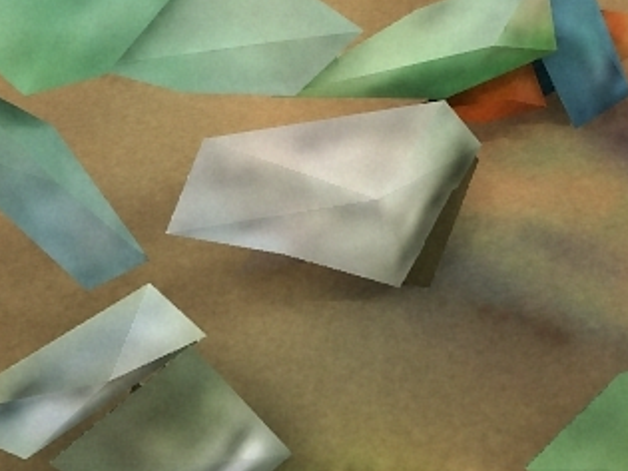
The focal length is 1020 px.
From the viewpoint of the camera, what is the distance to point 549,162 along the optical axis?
300mm

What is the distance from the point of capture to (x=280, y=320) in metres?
0.279

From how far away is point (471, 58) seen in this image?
273 millimetres

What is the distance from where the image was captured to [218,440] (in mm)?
232

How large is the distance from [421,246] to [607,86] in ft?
0.273

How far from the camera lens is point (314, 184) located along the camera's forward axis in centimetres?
25.0

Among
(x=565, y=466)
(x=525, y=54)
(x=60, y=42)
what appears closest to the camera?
(x=565, y=466)

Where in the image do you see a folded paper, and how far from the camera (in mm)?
(190,446), 228 mm

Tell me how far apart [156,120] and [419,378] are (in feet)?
0.484

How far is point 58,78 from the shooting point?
0.237m

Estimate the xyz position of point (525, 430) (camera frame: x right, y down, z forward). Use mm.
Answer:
(50, 46, 239)

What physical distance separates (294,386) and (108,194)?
105 millimetres

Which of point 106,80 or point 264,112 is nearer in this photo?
point 264,112

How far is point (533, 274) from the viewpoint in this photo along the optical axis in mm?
272

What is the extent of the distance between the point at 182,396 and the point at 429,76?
4.31 inches

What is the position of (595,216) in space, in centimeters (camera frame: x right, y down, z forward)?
(7.8, -0.5, 28.2)

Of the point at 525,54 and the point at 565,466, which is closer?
the point at 565,466

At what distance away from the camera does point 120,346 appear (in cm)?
22.1
